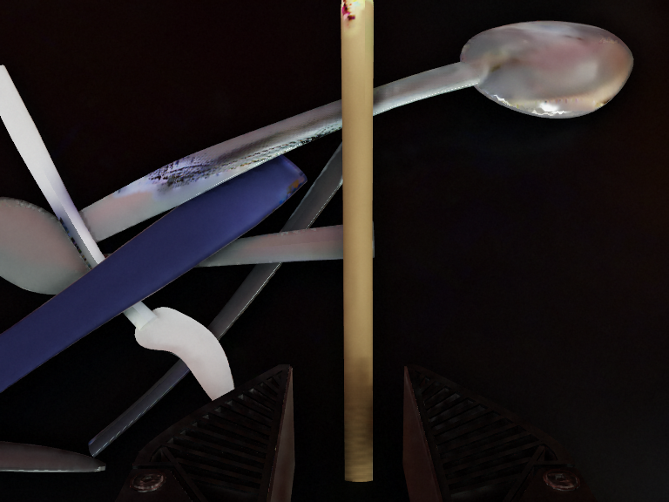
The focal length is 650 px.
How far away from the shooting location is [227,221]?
0.182 meters

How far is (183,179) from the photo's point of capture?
18.8cm

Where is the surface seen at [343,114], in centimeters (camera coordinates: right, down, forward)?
(0.3, -3.8, 17.9)

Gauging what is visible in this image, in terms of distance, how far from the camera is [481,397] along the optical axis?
0.446ft

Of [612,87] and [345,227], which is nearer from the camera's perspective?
[345,227]

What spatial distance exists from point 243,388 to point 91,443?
0.055 m

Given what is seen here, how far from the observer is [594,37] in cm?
20.4

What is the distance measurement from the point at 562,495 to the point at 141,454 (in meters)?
0.072

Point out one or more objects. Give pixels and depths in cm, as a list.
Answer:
- metal spoon (547, 82): 19.1 cm
- white utensil (155, 326): 17.9 cm
- thin wooden rod (360, 183): 17.3 cm
- dark blue utensil (212, 231): 18.1 cm

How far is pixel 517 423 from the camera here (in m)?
0.125

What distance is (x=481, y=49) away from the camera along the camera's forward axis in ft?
0.631

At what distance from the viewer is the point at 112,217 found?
189mm

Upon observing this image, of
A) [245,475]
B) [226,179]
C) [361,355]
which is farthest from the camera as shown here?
[226,179]

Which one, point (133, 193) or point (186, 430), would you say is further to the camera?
point (133, 193)

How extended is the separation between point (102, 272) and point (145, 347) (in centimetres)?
2.4

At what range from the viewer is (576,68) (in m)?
0.195

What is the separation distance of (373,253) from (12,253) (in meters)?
0.103

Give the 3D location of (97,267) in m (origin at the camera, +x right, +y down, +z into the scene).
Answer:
(-0.065, 0.005, 0.177)
